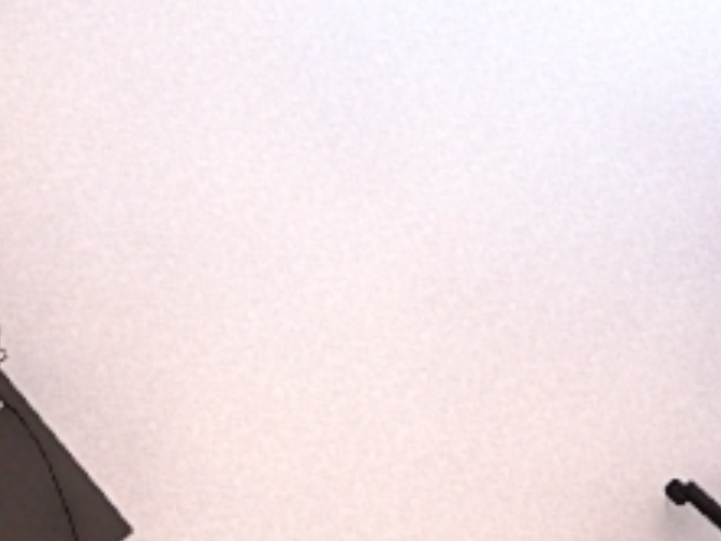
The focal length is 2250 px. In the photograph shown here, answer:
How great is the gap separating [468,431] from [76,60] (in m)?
1.193

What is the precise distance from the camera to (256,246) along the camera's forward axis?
16.026 ft

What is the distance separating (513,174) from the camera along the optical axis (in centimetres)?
506.9

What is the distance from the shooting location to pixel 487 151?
5079mm

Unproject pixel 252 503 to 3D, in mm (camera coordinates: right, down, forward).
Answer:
(-223, 485, 4658)

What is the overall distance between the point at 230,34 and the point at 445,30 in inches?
19.60

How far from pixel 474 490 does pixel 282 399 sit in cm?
45.0

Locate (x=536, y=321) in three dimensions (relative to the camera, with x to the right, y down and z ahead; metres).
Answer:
(0.384, 0.111, 4.941)

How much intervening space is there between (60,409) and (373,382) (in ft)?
2.209

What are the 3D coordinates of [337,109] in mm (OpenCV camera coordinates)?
(-52, -361, 5050)

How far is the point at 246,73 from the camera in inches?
198.53

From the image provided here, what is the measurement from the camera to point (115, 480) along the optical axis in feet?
15.162

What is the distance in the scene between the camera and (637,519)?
4.805m

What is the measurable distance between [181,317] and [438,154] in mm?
714

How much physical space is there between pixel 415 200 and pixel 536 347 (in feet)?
1.385

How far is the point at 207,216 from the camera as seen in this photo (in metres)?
4.890

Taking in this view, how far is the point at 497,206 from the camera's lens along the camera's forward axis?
16.504 ft

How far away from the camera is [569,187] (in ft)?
16.675
